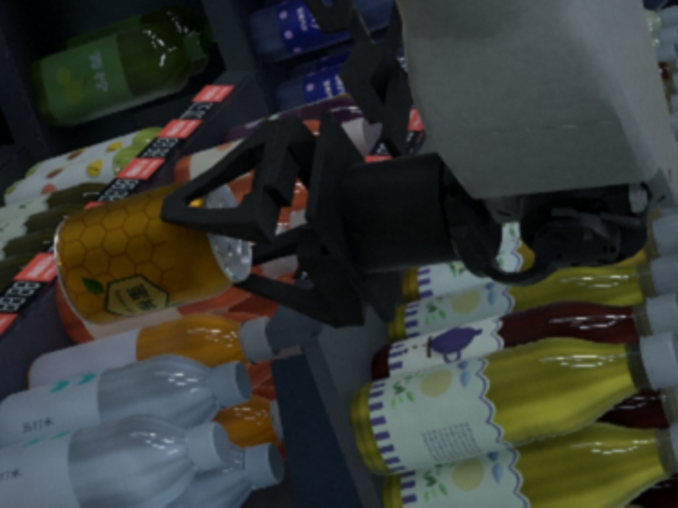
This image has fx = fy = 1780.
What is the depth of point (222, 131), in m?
1.885
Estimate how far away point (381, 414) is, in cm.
111.9
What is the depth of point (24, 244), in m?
1.810
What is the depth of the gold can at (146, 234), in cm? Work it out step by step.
Physical span ~ 6.5 cm
Endpoints: (135, 194), (168, 310)
Span in pixels = sqrt((168 - 135)**2 + (310 - 194)**2) = 121 px
Depth = focal length * physical span / span in pixels = 1780 * 6.5 / 121 = 95.6 cm
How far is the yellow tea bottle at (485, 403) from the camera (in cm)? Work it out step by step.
Physical span ~ 18.7 cm
Endpoints: (353, 436), (643, 364)
Span in pixels = sqrt((643 - 353)**2 + (436 - 364)**2) = 299 px
Depth = focal length * physical span / span in pixels = 1780 * 18.7 / 299 = 111.3 cm
